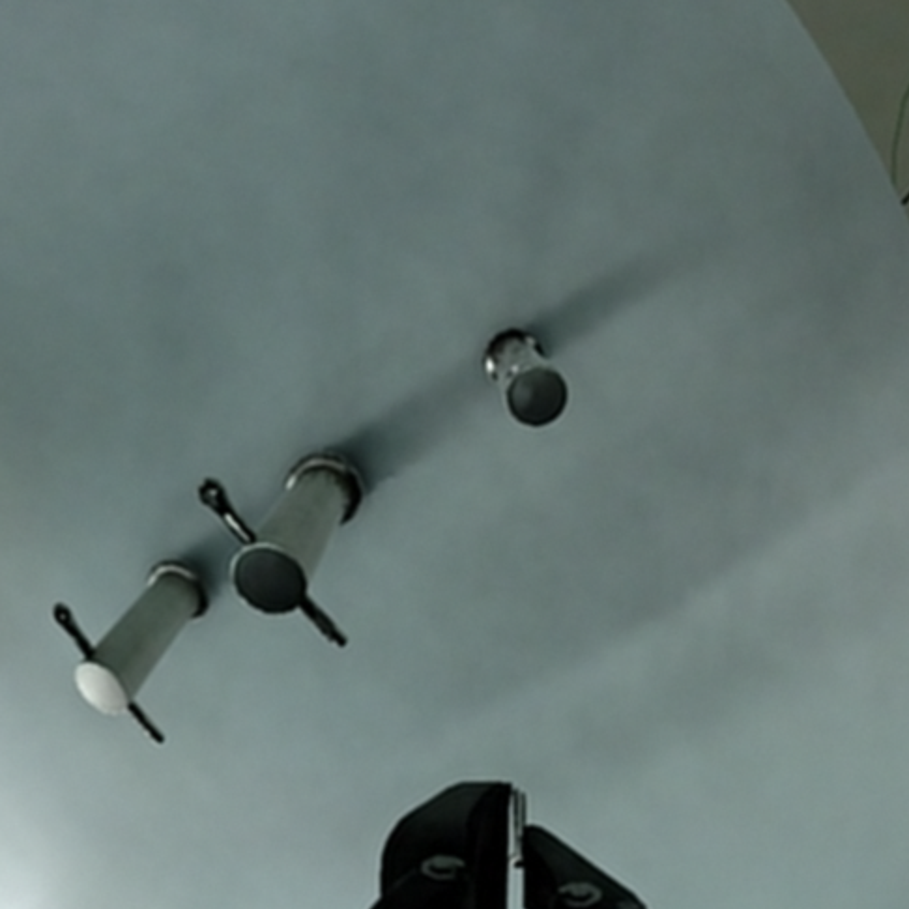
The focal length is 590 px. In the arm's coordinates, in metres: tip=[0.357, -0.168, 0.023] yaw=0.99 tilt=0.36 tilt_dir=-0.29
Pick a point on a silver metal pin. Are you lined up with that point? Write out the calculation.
Silver metal pin: pixel (186, 595)
Spot straight below the gripper: (501, 677)
Offset right in the picture ≈ -0.114 m
Offset up in the picture ≈ 0.042 m
Picture right, in the arm's axes = (cos(yaw), sin(yaw)) = (cos(0.99), sin(0.99)) = (0.549, 0.836)
Picture up, in the arm's axes = (-sin(yaw), cos(yaw)) = (-0.836, 0.549)
Move = offset right * picture right + offset up * picture up = -0.114 * (0.549, 0.836) + 0.042 * (-0.836, 0.549) = (-0.098, -0.072) m
Target = tip + move = (0.357, -0.168) + (-0.098, -0.072) = (0.259, -0.240) m
Distance to move = sqrt((-0.098)^2 + (-0.072)^2) = 0.122 m
Lined up (within 0.02 m)? 0.122 >= 0.02, so no
